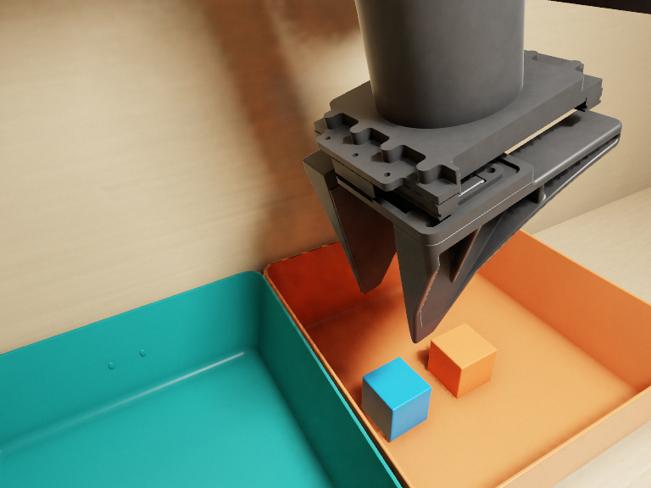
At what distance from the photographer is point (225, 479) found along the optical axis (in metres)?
0.27

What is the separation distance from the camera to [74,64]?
0.734ft

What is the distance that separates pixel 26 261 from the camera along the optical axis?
0.841 ft

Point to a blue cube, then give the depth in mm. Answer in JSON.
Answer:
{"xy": [388, 385], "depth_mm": 284}

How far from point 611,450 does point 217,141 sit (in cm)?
28.8

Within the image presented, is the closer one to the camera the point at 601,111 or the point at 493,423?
the point at 493,423

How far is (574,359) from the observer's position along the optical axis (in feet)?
1.09

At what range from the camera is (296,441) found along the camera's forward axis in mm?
291

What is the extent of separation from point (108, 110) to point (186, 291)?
12.2 cm

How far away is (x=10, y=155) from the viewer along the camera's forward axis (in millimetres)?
229

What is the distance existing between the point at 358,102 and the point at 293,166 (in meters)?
0.11

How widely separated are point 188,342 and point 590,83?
10.75 inches

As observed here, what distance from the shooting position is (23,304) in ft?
0.88

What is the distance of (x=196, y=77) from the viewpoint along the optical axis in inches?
9.91

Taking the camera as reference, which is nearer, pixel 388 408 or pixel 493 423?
pixel 388 408

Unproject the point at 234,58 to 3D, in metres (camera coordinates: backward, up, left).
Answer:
(-0.256, 0.098, 0.048)

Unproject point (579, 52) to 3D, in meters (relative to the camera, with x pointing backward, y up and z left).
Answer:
(-0.377, 0.150, -0.198)

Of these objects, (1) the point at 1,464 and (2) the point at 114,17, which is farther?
(1) the point at 1,464
